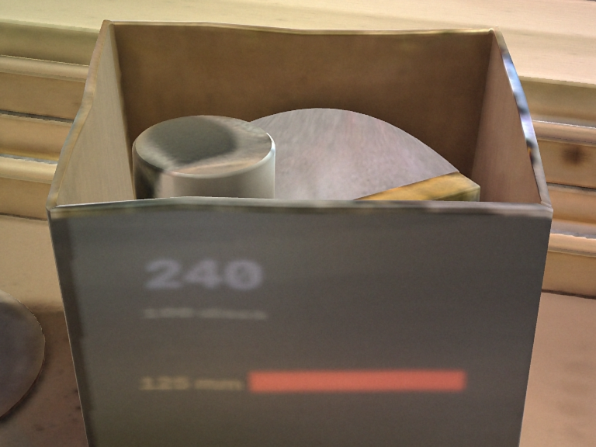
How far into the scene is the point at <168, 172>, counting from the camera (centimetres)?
Roughly 39.0 cm
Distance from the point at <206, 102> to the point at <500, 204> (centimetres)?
Roughly 15.5 cm
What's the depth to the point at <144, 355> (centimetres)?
Roughly 37.1 cm
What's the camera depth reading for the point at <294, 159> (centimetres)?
Roughly 44.0 cm
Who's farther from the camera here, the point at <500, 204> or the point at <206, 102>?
The point at <206, 102>
